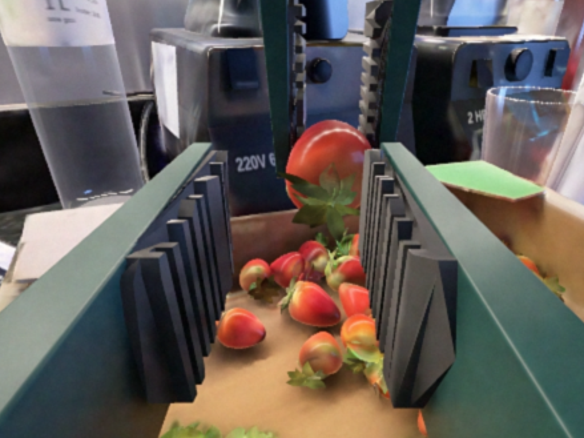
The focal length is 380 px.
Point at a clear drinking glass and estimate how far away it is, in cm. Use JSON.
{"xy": [524, 125], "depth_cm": 28.7}
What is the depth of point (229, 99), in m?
0.265
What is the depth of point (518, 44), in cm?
36.4
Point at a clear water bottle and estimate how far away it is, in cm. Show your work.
Pixel: (29, 15)
Opposite edges: (14, 67), (112, 33)
Size in pixels = √((112 − 14)² + (67 − 33)²) = 104 px
True size ≈ 8.2 cm
Depth = focal length × true size / size in pixels = 380 × 8.2 / 104 = 30.0 cm
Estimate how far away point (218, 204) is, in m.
0.065
